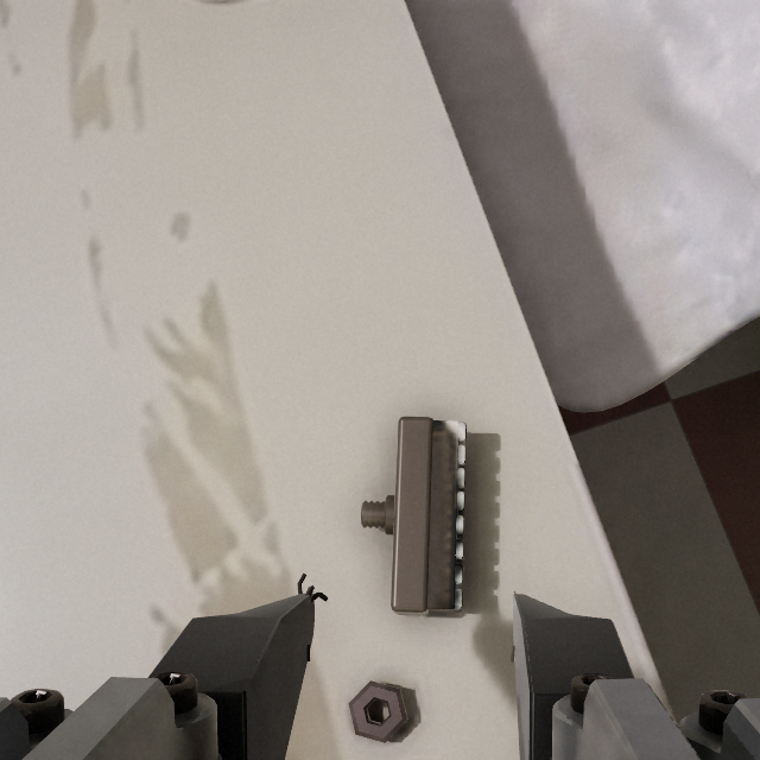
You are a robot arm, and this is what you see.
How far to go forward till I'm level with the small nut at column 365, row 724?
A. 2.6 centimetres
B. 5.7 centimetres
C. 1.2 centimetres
A
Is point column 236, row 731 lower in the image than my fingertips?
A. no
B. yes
B
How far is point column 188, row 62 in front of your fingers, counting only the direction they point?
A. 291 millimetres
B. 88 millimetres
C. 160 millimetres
B
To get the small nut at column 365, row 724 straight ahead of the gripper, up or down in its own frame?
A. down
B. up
A
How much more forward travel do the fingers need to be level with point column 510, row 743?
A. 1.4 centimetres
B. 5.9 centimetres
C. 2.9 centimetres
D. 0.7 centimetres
C
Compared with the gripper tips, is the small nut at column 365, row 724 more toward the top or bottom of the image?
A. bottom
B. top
A
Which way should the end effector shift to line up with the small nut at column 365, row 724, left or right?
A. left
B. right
A
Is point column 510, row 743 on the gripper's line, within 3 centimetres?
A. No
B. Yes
A
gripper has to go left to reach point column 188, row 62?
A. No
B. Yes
B
